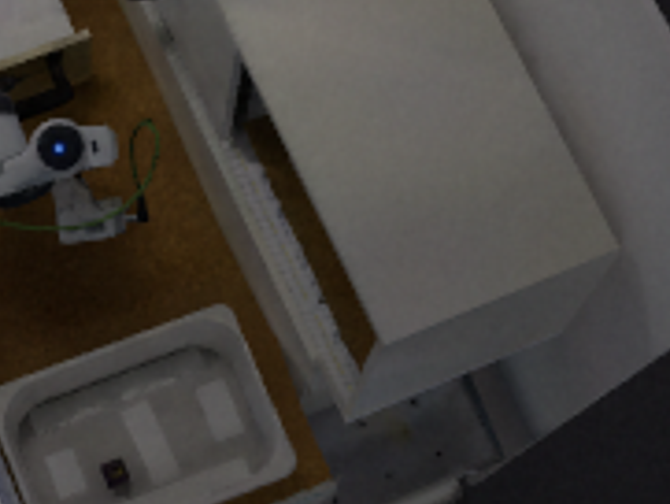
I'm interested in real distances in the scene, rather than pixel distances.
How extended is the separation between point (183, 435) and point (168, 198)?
15.91 inches

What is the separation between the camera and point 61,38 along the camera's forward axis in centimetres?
340.9

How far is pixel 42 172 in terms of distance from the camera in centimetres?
314.6

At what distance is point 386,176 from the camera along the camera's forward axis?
2903 mm

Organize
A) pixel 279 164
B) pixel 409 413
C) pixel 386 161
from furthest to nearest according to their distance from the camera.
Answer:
pixel 409 413, pixel 279 164, pixel 386 161

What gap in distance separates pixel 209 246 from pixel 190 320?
193 millimetres

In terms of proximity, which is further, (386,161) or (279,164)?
(279,164)

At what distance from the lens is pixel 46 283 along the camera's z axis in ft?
11.336

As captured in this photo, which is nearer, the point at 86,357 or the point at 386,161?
the point at 386,161

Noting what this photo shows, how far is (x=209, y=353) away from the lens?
3439mm

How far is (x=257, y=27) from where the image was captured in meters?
2.953

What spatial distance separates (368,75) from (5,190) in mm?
595

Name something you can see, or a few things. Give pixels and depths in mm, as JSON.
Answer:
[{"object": "white plastic bin", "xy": [124, 394], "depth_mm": 3402}]

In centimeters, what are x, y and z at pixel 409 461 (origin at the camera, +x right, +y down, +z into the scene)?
(12.4, 35.1, 361.6)

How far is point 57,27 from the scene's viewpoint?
3.484 metres

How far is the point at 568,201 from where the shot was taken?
2921 millimetres

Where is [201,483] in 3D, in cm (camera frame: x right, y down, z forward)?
(-21.0, 36.3, 336.6)

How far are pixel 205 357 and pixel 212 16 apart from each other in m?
0.636
